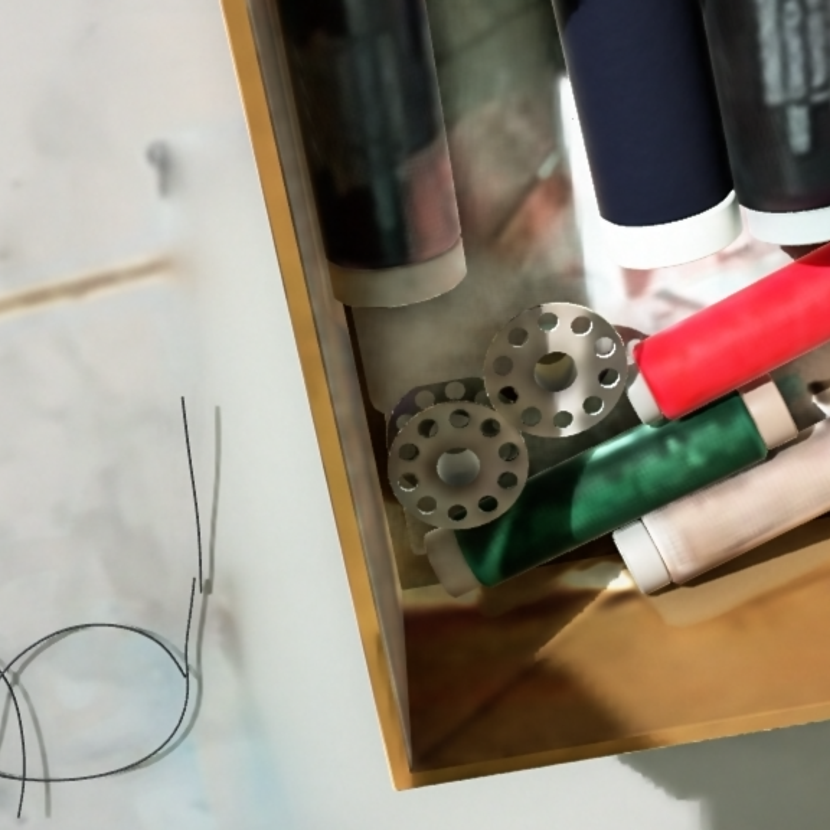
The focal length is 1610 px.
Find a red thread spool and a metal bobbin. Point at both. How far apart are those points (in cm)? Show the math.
Red thread spool: at (787, 299), depth ≈ 22.8 cm
Metal bobbin: at (543, 395), depth ≈ 23.2 cm
Difference in the image plane ≈ 3.7 cm
Depth difference = 23.2 − 22.8 = 0.4 cm
Distance = √(difference in the image plane² + depth difference²) = √(3.7² + 0.4²) = 3.7 cm
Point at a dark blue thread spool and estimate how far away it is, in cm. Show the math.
Location: (663, 205)
Edges: (582, 139), (720, 112)
Span in the image = √((720 − 582)² + (139 − 112)²) = 141 px
True span ≈ 1.9 cm
Depth = focal length × true span ÷ span in the image = 1610 × 1.9 ÷ 141 = 21.7 cm
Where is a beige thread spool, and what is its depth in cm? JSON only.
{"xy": [709, 539], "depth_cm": 23.8}
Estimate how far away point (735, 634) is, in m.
0.231
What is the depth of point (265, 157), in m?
0.182
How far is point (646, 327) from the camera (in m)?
0.239
